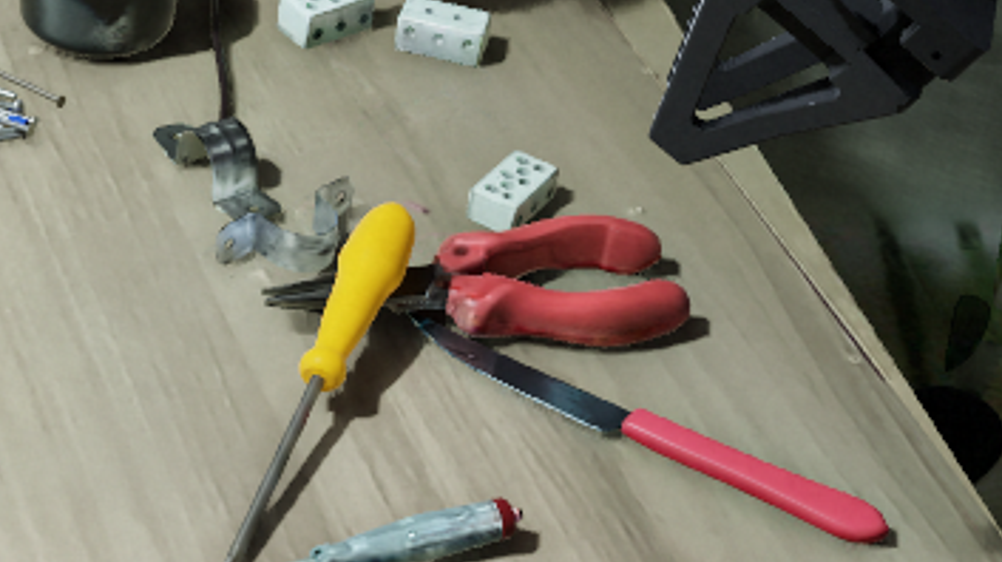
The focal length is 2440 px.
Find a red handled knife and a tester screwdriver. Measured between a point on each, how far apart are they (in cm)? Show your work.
Red handled knife: pixel (750, 478), depth ≈ 85.4 cm
Tester screwdriver: pixel (492, 523), depth ≈ 80.9 cm
Gap in the image plane ≈ 9.3 cm
Depth gap = 85.4 - 80.9 = 4.5 cm
Straight-line distance = sqrt(gap in the image plane^2 + depth gap^2) = sqrt(9.3^2 + 4.5^2) = 10.3 cm
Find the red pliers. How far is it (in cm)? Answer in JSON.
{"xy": [481, 290], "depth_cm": 89.6}
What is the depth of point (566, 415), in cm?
88.1
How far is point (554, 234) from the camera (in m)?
0.932
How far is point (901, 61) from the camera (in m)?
0.655
